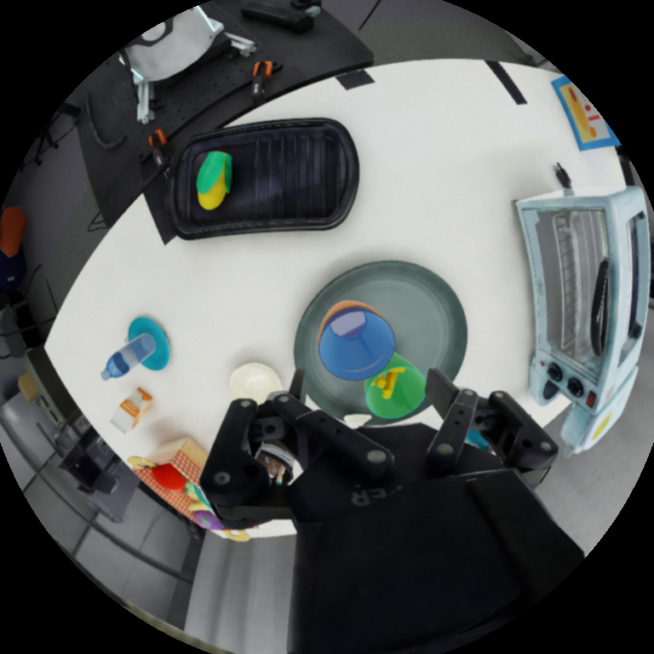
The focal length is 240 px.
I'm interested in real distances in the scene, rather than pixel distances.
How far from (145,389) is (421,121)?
66.4 centimetres

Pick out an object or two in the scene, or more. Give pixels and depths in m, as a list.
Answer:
- translucent blue bottle [138, 347]: 0.287 m
- toy juice carton [130, 406]: 0.315 m
- light blue toaster oven [588, 327]: 0.184 m
- teal plate [153, 363]: 0.342 m

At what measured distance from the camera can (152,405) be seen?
38.0 cm

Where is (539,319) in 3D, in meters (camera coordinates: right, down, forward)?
(0.366, -0.012, 0.296)

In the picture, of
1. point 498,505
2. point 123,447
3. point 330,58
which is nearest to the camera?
point 498,505

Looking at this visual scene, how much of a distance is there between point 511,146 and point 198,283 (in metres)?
0.562

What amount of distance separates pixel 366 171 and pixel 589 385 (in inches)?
18.01

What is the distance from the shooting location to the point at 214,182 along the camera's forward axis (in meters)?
0.226

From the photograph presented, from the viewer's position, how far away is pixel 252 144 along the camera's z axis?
24.4cm

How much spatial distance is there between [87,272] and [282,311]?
16.22 inches

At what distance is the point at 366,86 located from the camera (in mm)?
215

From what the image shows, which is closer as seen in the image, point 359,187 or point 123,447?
point 359,187

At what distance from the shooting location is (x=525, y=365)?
372 mm

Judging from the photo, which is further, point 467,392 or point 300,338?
point 300,338

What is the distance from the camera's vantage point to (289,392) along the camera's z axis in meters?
0.123

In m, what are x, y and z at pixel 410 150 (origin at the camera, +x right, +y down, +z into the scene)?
(0.116, -0.244, 0.252)

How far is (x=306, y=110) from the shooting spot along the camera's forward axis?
23.1cm

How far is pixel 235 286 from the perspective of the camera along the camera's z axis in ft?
1.021
